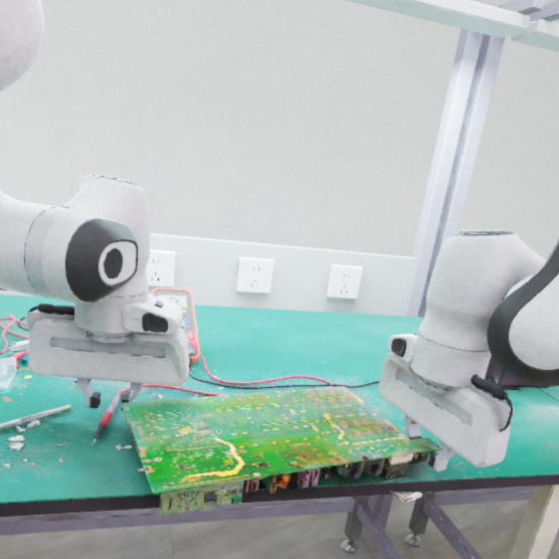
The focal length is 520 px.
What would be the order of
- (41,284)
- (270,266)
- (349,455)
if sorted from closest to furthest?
(41,284) → (349,455) → (270,266)

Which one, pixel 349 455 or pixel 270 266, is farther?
pixel 270 266

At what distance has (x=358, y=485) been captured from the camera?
0.603 metres

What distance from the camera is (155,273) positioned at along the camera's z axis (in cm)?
122.7

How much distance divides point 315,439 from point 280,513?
3.000 ft

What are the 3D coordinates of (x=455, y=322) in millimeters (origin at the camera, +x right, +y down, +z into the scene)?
(198, 51, 579)

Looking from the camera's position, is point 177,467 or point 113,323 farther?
point 113,323

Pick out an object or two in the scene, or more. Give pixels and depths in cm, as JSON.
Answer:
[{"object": "circuit board", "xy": [327, 425], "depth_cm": 66.2}]

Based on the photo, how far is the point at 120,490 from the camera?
1.758 ft

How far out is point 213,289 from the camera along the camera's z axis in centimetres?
128.2

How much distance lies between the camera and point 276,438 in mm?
612

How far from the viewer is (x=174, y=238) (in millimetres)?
1231

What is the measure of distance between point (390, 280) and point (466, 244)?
838mm

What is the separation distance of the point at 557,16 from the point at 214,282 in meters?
0.910

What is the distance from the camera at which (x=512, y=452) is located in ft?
2.397

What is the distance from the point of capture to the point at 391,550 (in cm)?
127.1

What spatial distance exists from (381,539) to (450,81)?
46.52 inches

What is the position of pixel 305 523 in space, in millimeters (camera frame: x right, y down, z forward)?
(85, 806, 1607)
